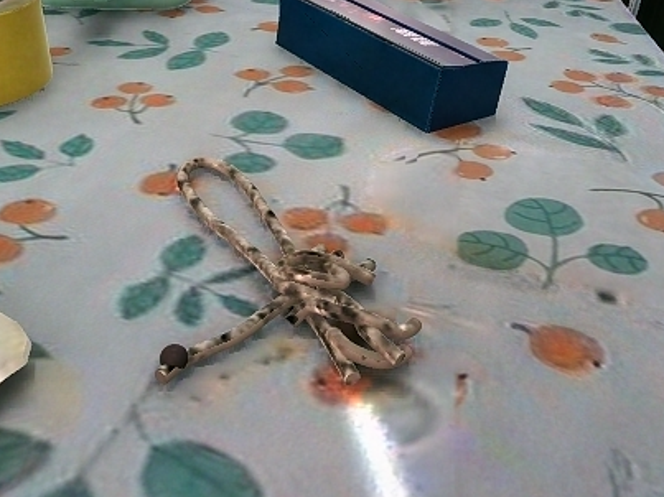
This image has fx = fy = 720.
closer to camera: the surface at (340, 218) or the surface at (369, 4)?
the surface at (340, 218)
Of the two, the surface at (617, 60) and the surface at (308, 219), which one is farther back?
the surface at (617, 60)
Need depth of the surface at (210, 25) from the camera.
529 mm
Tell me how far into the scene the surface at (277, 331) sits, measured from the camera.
257 mm
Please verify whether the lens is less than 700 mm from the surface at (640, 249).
yep
